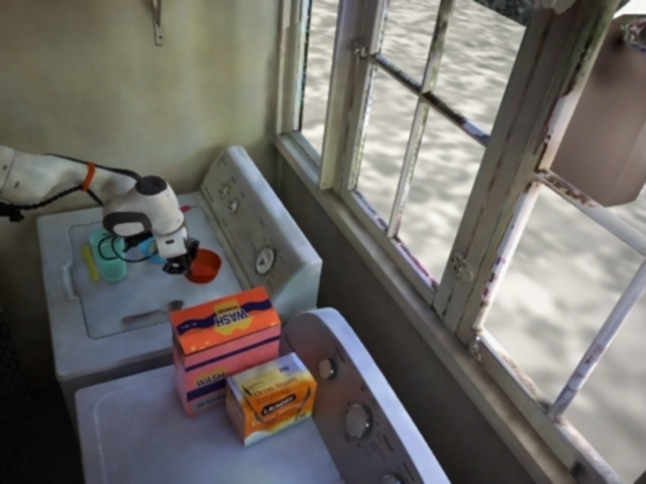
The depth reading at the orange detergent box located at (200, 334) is 4 ft.
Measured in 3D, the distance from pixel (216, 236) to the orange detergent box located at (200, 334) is 2 ft.
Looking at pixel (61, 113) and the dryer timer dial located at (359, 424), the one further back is pixel (61, 113).
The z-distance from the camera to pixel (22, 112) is 5 ft.
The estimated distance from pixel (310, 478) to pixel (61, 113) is 4 ft.
